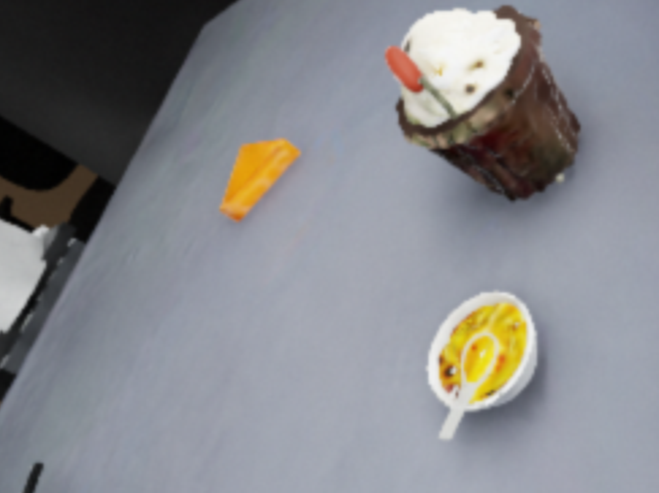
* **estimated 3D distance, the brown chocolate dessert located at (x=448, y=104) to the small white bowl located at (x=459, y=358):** 8.1 centimeters
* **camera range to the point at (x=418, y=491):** 20.0 centimeters
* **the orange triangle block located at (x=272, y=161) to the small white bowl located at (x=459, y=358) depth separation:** 21.3 centimeters
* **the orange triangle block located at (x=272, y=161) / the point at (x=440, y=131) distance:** 21.3 centimeters
